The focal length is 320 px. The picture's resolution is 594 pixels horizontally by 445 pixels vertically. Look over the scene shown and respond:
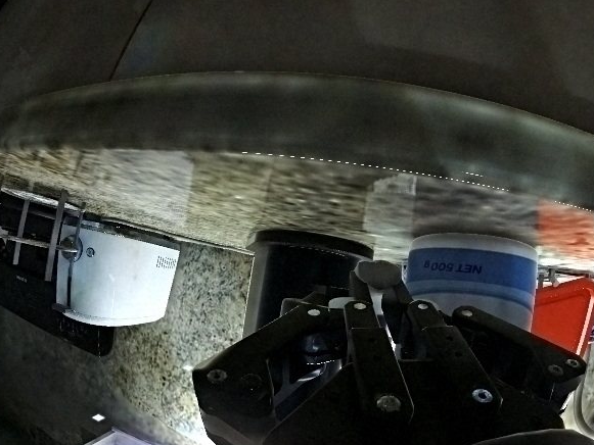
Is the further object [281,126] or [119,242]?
[119,242]

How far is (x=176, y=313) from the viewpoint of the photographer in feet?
2.412

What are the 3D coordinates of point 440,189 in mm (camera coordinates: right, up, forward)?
(61, 15, 129)

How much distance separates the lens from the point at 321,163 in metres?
0.128

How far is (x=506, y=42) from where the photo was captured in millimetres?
146

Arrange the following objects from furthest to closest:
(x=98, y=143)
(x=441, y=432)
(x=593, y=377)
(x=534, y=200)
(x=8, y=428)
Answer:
(x=8, y=428) → (x=593, y=377) → (x=98, y=143) → (x=534, y=200) → (x=441, y=432)

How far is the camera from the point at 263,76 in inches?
5.14

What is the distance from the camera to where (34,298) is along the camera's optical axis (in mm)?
735

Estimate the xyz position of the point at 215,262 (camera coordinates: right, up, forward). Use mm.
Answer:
(-194, -94, 744)

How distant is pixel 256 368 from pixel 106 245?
1.673 feet

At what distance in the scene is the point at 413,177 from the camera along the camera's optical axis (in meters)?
0.122

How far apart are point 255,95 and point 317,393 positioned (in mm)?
114

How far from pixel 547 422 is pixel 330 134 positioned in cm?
12.0

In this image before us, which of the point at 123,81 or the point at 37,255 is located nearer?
the point at 123,81

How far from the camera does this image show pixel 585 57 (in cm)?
13.7

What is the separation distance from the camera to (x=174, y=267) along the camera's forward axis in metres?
0.690

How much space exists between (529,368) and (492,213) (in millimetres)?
86
